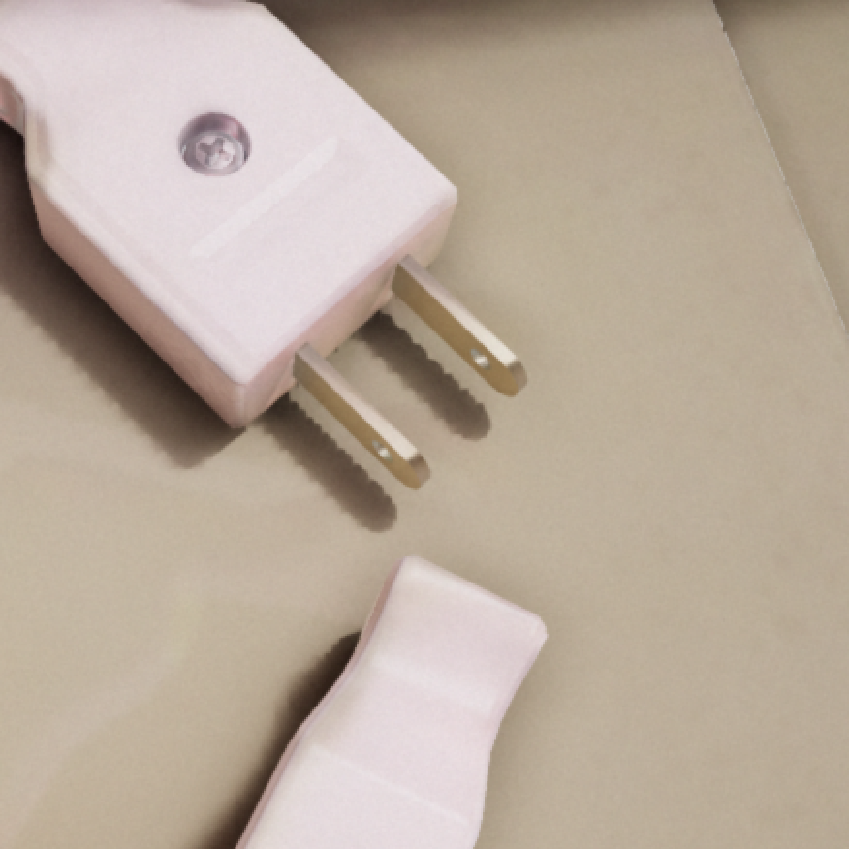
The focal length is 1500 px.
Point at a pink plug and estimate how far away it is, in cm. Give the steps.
Position in the image: (196, 204)
Endpoints: (122, 319), (352, 89)
Size in the image = √((352 - 122)² + (319 - 89)²) = 325 px
Real size ≈ 2.9 cm
Depth = focal length × real size / size in the image = 1500 × 2.9 / 325 = 13.4 cm
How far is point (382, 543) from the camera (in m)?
0.14
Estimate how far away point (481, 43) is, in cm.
15.8
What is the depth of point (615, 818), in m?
0.13
